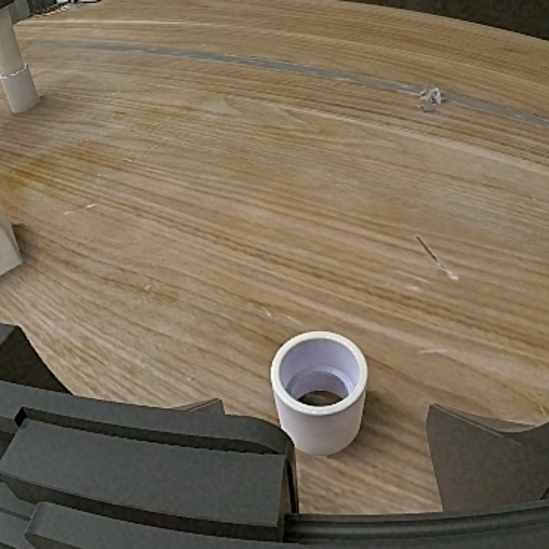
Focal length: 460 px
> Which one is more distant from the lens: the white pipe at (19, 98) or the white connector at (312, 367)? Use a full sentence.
Of the white pipe at (19, 98) and the white connector at (312, 367), the camera is farther from the white pipe.
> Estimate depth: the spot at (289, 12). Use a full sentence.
The estimated depth of the spot at (289, 12) from the camera is 55.2 centimetres.
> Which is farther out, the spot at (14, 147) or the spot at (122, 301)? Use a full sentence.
Of the spot at (14, 147) and the spot at (122, 301), the more remote from the camera is the spot at (14, 147).
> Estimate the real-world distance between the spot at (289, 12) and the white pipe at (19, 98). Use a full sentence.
Taking depth into account, the spot at (289, 12) and the white pipe at (19, 98) are 36.8 centimetres apart.
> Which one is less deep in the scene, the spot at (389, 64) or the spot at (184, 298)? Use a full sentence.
Between the spot at (184, 298) and the spot at (389, 64), the nearer to the camera turns out to be the spot at (184, 298).
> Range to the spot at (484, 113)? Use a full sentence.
From the viewpoint of this photo, the spot at (484, 113) is 34.3 centimetres away.
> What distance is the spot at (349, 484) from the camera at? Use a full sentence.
The depth of the spot at (349, 484) is 16.7 centimetres.
